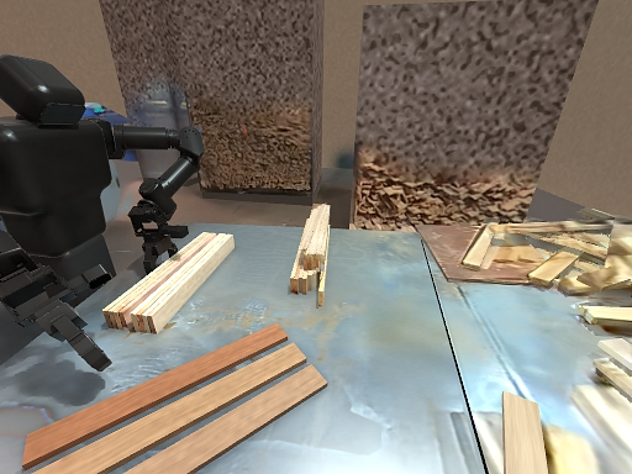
From the camera's point of view, is the single plank located at (528, 446) more than 85 cm away? Reply YES or NO.
NO.

nearer the camera? the surface at (324, 249) or the surface at (444, 357)
The surface at (444, 357), I think.

Give me the direct distance from the surface at (444, 357) to the single plank located at (528, 446).
I'd say 22.4 cm.

How far back from the lens is the surface at (378, 385)?
65.4 cm.

How far is it from the surface at (324, 249) over to the surface at (67, 430)?
Around 72.5 cm, point to point.

the surface at (326, 214) vs the surface at (67, 430), which is further away
the surface at (326, 214)

So how far away from us is the surface at (319, 451) in this picture?
The camera is 53.1 cm from the surface at (319, 451).

